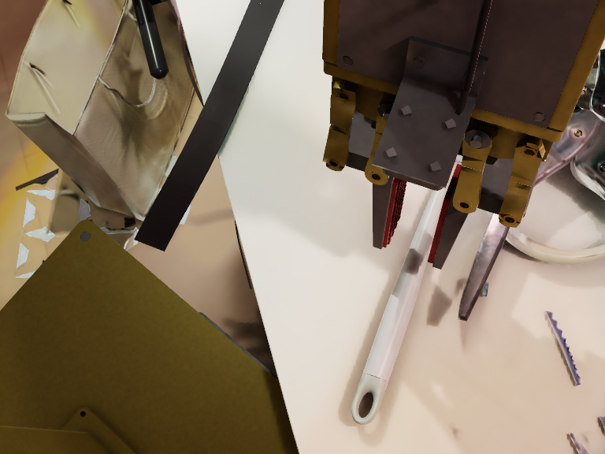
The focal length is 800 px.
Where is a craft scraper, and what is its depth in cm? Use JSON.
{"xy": [375, 377], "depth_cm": 40.2}
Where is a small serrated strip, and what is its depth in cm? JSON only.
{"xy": [552, 321], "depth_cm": 41.1}
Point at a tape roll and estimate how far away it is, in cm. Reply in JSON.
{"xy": [553, 256], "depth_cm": 40.8}
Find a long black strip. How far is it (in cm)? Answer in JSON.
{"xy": [229, 75], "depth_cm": 47.2}
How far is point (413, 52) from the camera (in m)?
0.273
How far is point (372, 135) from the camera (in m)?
0.354
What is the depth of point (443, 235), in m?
0.372
